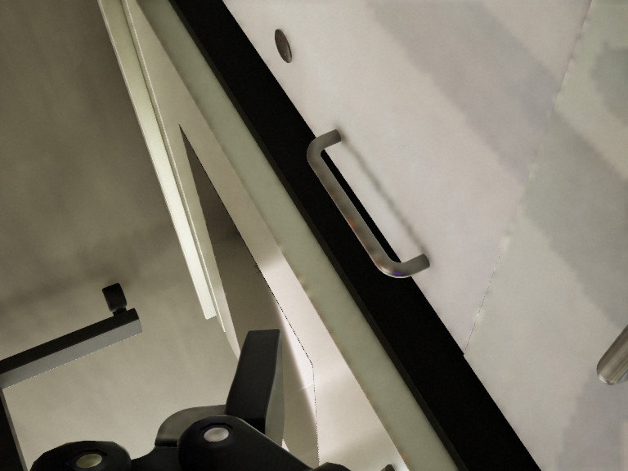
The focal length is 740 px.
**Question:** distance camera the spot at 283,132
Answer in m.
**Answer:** 0.516 m

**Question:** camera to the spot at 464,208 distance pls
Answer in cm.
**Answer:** 33.6 cm

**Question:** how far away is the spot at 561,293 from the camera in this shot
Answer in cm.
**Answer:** 28.6 cm

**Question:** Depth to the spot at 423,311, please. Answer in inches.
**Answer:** 17.3 in

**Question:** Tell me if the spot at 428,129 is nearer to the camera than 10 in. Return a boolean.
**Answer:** False

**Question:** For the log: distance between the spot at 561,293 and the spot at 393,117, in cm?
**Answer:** 12.8 cm

